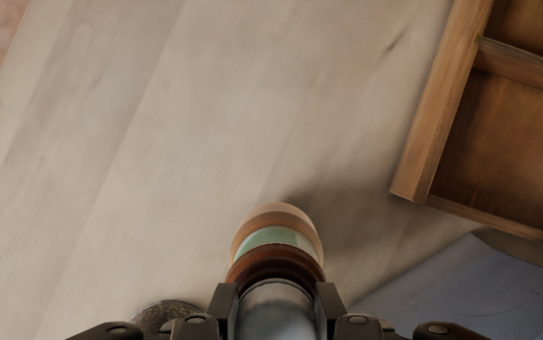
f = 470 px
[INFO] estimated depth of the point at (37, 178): 318 mm
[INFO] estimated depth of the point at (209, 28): 314 mm
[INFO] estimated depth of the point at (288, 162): 319 mm
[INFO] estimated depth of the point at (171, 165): 319 mm
